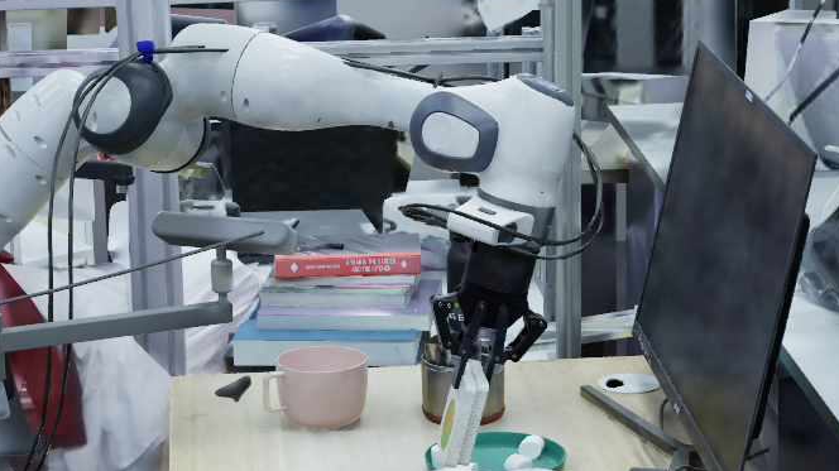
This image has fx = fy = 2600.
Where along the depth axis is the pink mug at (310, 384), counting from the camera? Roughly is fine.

12 feet

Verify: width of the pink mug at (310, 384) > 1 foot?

No

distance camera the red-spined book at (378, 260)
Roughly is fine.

13 feet

